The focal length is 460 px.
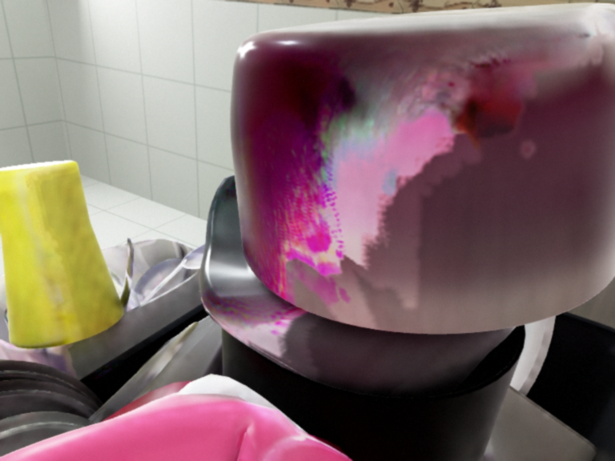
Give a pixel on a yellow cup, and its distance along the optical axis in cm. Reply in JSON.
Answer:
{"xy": [46, 234], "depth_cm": 31.6}

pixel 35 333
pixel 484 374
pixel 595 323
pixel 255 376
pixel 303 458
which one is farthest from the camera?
pixel 595 323

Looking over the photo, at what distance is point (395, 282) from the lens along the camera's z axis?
0.155 m

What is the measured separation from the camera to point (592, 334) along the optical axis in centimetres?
42.2

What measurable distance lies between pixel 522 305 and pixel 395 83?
87 mm

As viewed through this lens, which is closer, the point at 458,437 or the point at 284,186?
the point at 284,186

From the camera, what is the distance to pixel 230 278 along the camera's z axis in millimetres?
217

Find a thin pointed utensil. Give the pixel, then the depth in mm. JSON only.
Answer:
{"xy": [130, 254], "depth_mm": 311}

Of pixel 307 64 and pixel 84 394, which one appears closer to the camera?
pixel 307 64

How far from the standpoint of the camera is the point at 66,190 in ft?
1.056

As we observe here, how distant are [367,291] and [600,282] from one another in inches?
3.49

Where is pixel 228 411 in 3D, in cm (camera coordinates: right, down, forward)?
(-2.5, 5.8, 14.5)

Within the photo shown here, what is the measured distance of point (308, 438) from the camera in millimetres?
139

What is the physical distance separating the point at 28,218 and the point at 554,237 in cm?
31.5

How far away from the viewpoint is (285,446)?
0.423ft

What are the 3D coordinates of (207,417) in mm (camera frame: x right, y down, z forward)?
(-31, 58, 142)

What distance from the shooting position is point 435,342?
0.176 meters

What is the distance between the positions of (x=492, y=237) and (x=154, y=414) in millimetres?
119

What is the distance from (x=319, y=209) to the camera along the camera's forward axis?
15.7cm
